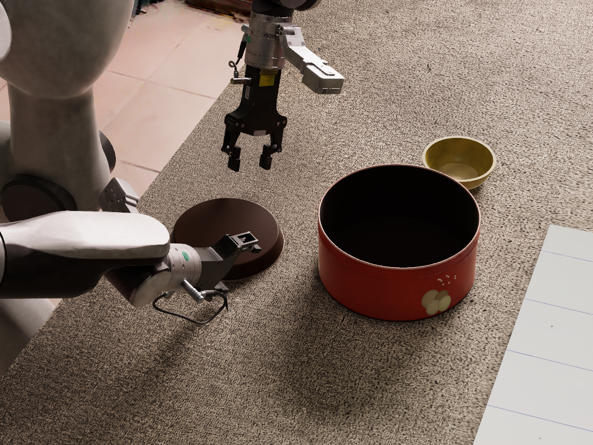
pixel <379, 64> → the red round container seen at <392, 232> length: 40 cm
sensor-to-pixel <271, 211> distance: 222 cm
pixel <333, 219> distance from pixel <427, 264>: 14 cm
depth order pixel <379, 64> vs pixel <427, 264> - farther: pixel <379, 64>
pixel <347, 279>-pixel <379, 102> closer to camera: pixel <347, 279>
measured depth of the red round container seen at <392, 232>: 218 cm
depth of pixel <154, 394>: 196 cm
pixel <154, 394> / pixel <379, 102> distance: 67 cm
